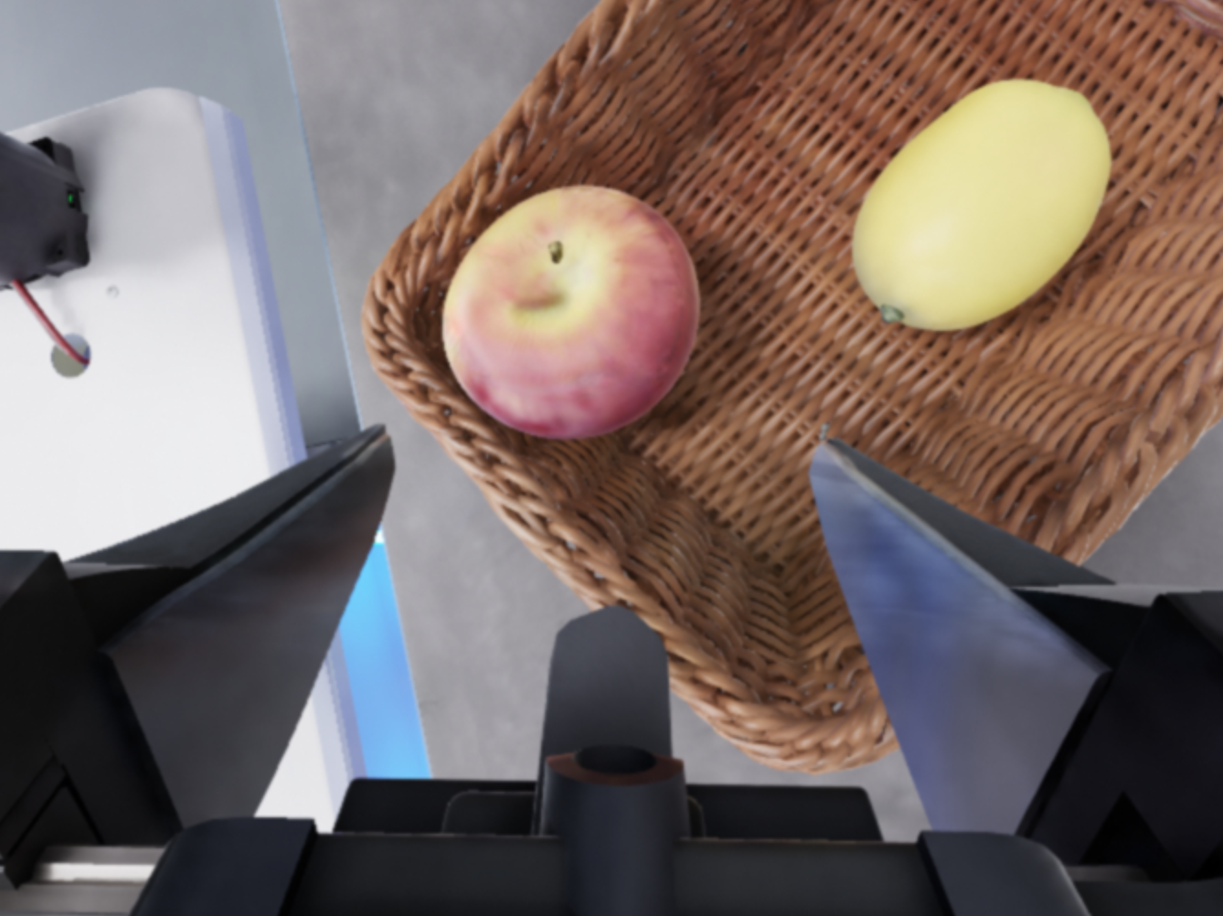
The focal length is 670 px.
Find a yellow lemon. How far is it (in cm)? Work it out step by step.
Pixel: (991, 209)
Opposite edges: (921, 131), (1044, 283)
Apparent size = √((1044 − 921)² + (283 − 131)²) = 196 px
Real size ≈ 5.3 cm
Distance = focal length × real size / apparent size = 670 × 5.3 / 196 = 18.1 cm
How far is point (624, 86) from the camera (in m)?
0.211
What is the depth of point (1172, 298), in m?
0.185
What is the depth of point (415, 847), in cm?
4.0
